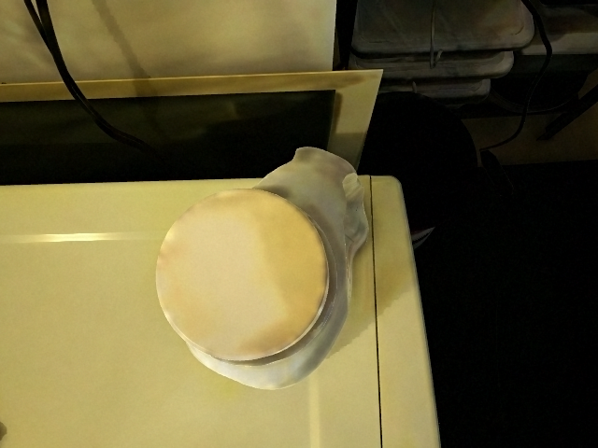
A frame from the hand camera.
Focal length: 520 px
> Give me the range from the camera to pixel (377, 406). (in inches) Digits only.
15.1
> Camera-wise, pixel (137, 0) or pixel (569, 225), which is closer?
pixel (137, 0)
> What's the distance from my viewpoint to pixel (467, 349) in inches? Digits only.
52.8
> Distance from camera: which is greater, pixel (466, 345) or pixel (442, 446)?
pixel (466, 345)
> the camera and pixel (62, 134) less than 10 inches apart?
Nope.
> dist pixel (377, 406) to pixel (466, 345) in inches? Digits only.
41.1
